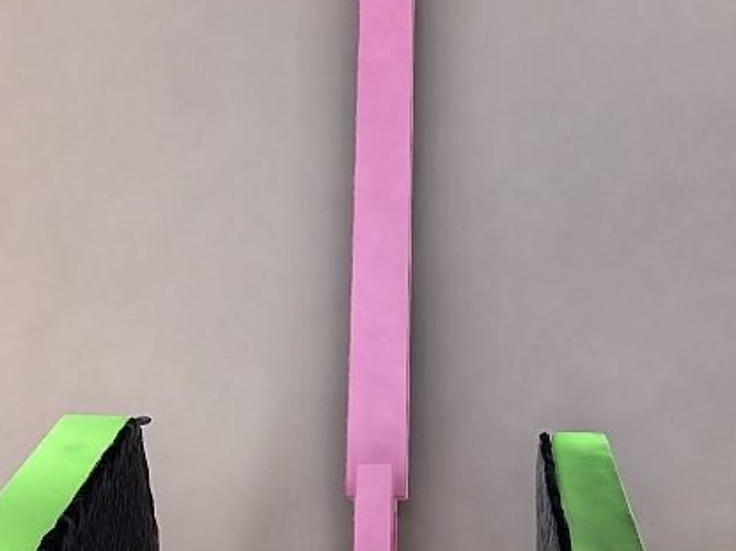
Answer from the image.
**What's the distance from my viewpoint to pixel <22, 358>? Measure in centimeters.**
roughly 18.4 cm

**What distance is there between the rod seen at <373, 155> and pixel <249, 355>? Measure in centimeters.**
roughly 4.3 cm

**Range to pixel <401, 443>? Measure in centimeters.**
roughly 16.1 cm

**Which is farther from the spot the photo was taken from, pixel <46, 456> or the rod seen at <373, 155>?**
the rod seen at <373, 155>

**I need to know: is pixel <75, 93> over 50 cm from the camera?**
no

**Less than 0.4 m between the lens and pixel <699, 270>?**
yes

